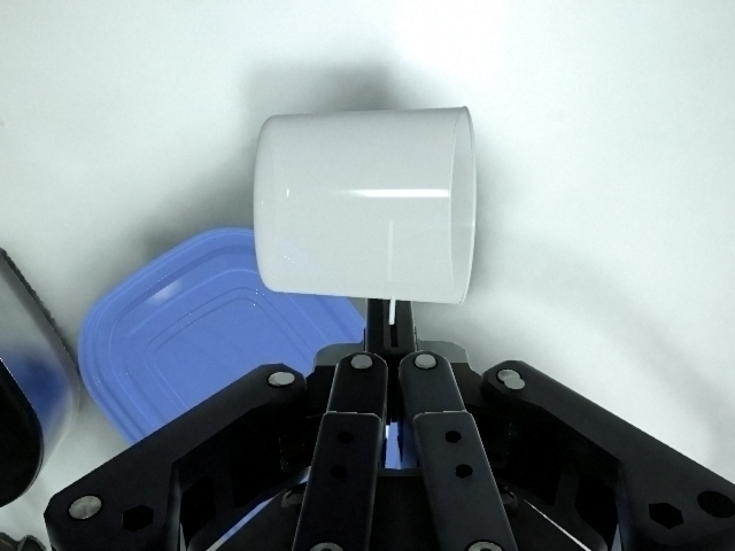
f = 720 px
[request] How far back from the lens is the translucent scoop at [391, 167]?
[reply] Approximately 15.7 cm.
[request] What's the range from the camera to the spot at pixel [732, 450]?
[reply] Estimated at 33.6 cm.
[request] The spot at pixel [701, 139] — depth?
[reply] It's about 28.2 cm away.
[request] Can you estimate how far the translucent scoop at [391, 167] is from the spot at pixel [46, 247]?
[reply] About 19.4 cm apart.
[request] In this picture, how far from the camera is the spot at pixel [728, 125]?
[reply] It's about 28.0 cm away.
